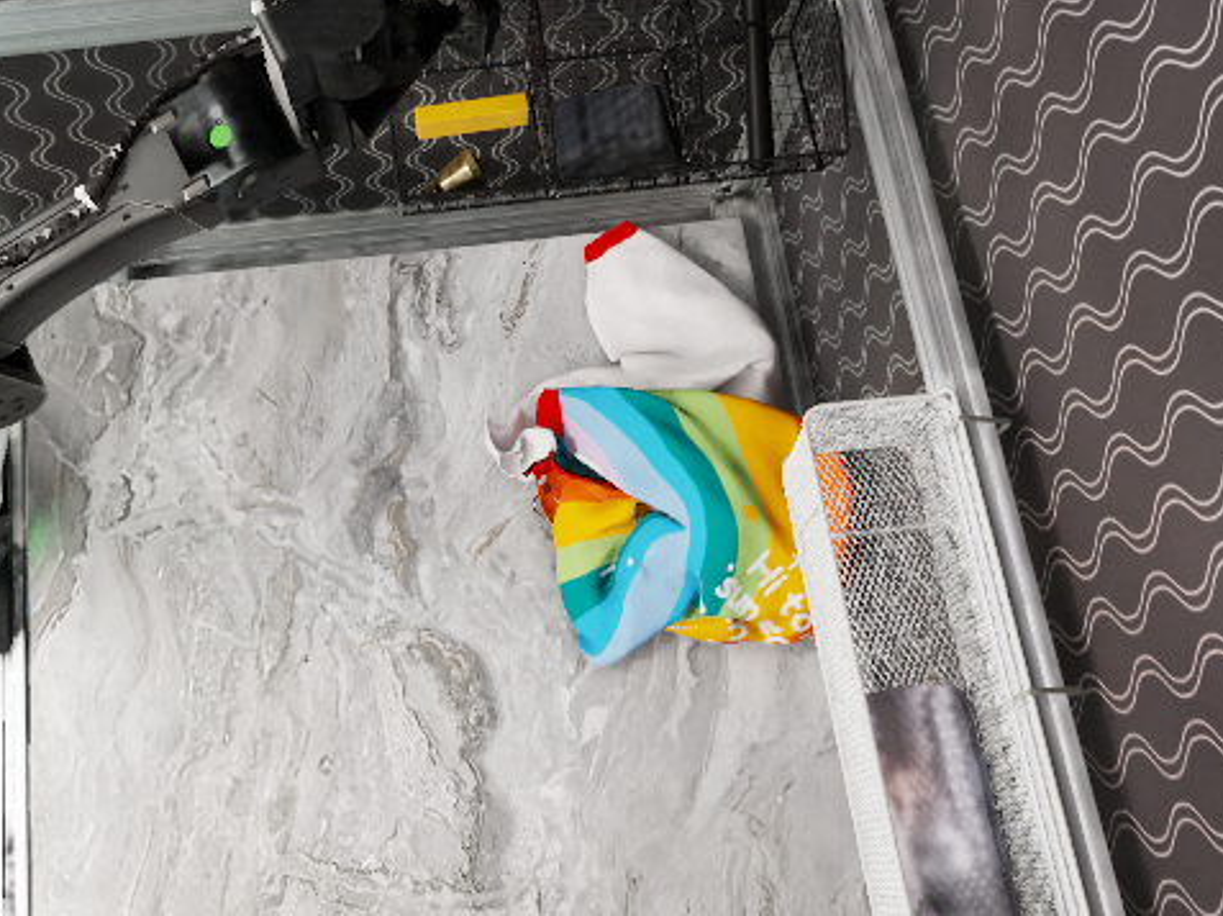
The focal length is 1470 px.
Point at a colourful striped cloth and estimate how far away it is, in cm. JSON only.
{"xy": [678, 511], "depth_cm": 127.0}
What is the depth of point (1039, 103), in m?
0.91
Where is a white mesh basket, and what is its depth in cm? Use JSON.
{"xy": [796, 473], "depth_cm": 102.0}
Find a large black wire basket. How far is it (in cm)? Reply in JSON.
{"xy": [549, 191], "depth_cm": 112.6}
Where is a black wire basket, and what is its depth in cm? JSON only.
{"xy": [819, 155], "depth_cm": 110.6}
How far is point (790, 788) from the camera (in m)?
1.27
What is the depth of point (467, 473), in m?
1.36
